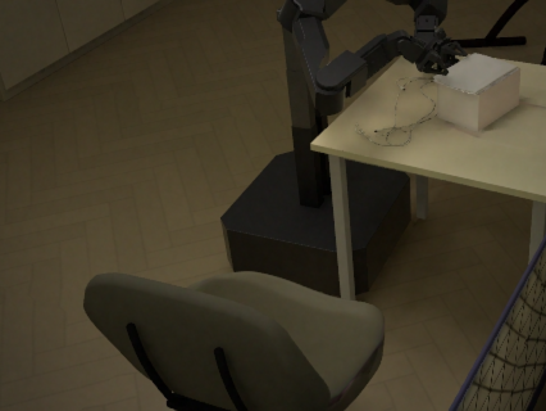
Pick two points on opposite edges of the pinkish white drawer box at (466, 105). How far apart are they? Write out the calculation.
Actual size ≈ 27.8 cm
Endpoints: (437, 111), (518, 95)
Size in the image = √((518 - 437)² + (111 - 95)²) = 83 px
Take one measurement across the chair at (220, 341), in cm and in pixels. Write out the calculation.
Actual size ≈ 72.5 cm
Endpoints: (109, 341), (384, 341)
Size in the image = 384 - 109 = 275 px
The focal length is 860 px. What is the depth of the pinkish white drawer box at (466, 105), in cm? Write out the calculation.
Distance from the camera = focal length × actual size / size in the image = 860 × 27.8 / 83 = 288.0 cm
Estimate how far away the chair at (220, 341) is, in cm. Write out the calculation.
Distance from the camera = focal length × actual size / size in the image = 860 × 72.5 / 275 = 226.7 cm
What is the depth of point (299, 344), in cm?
238.4
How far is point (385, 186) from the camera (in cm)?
343.2
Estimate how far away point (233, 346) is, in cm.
191.6
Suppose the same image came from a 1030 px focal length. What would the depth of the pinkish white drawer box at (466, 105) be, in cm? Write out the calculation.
Distance from the camera = focal length × actual size / size in the image = 1030 × 27.8 / 83 = 345.0 cm
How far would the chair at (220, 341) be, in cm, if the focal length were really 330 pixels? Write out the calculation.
Distance from the camera = focal length × actual size / size in the image = 330 × 72.5 / 275 = 87.0 cm
